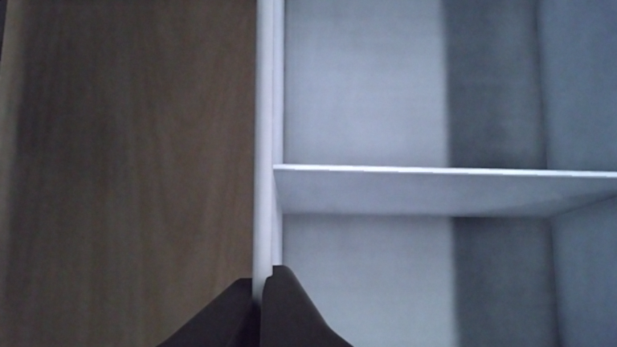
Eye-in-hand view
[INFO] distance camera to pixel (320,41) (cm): 18.8
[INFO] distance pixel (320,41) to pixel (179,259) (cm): 9.2
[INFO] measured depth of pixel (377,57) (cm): 18.9
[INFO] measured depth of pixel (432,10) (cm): 19.3
